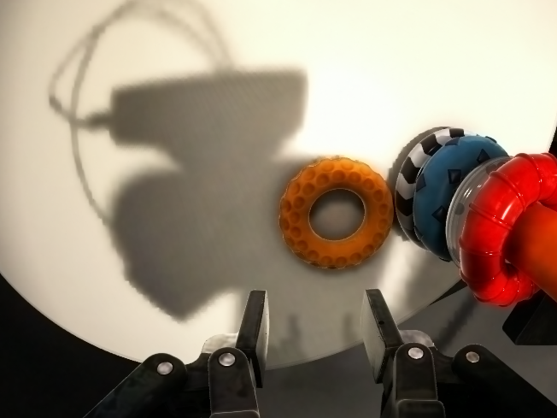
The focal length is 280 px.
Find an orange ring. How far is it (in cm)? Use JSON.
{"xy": [301, 240], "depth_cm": 20.1}
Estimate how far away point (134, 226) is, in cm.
21.8
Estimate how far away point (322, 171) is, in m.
0.188
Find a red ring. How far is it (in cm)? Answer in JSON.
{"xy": [491, 214], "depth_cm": 11.0}
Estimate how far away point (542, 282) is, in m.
0.092
